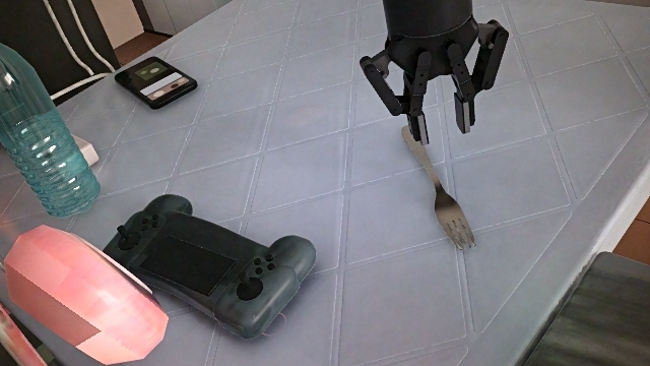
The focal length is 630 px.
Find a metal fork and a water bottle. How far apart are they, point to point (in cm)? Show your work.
Metal fork: at (444, 202), depth ≈ 61.4 cm
Water bottle: at (20, 97), depth ≈ 63.8 cm
Offset in the image plane ≈ 43.9 cm
Depth offset = 63.8 − 61.4 = 2.4 cm
Distance = √(offset in the image plane² + depth offset²) = √(43.9² + 2.4²) = 44.0 cm
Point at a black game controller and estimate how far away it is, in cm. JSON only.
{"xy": [181, 247], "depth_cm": 60.4}
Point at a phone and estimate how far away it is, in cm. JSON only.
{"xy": [158, 83], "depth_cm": 94.3}
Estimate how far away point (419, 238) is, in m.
0.589
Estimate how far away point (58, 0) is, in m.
1.271
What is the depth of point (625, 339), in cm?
46.4
